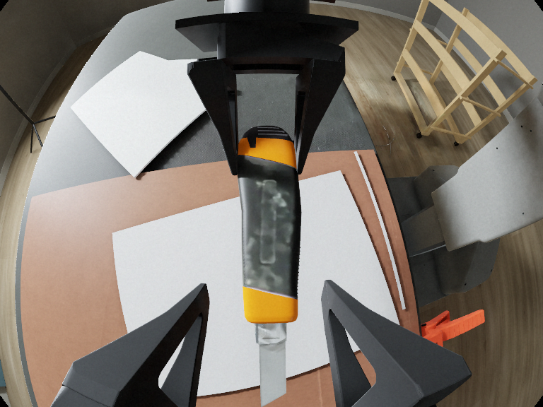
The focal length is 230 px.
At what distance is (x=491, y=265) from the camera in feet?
1.78

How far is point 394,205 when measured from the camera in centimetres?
26.5

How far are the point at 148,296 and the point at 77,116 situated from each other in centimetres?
38.8

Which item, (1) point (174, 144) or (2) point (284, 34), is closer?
(2) point (284, 34)

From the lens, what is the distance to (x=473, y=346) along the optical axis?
0.74 m

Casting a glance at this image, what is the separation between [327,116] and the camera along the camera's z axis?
315mm

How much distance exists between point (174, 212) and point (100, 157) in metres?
0.17

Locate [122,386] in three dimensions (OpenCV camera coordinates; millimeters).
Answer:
(-33, 41, 32)

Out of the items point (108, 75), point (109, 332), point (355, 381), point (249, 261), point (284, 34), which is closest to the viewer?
point (355, 381)

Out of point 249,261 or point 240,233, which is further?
point 240,233

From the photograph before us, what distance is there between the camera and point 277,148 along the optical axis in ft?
0.53

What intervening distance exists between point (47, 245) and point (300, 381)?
1.246 feet

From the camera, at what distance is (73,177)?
266 millimetres

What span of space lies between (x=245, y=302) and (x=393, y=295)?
185 mm

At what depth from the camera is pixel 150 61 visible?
1.181 ft

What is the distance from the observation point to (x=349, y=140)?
300mm

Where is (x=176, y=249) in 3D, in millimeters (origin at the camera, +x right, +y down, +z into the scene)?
(-102, 50, 228)
